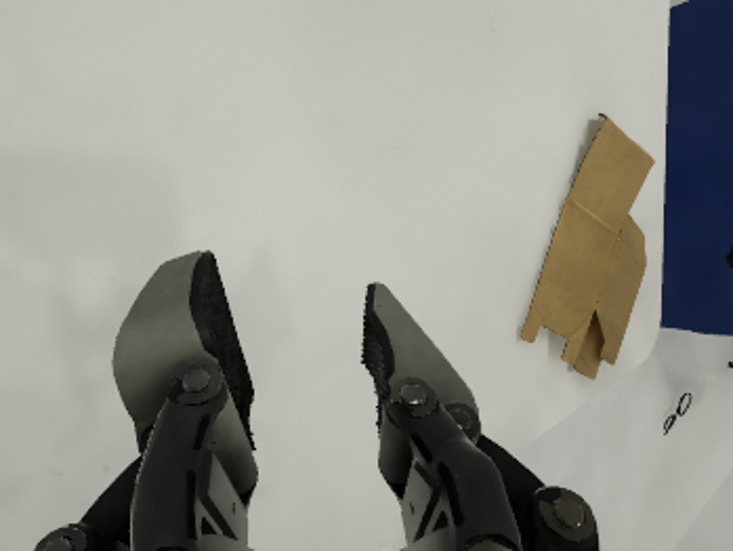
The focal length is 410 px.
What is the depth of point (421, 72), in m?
0.276
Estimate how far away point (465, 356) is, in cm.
33.6
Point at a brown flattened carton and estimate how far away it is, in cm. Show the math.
Location: (591, 284)
Endpoints: (563, 361), (636, 142)
Span in pixels = √((636 - 563)² + (361 - 142)²) = 231 px
Actual span ≈ 22.0 cm
Depth = focal length · actual span / span in pixels = 410 · 22.0 / 231 = 39.0 cm
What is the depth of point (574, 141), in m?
0.381
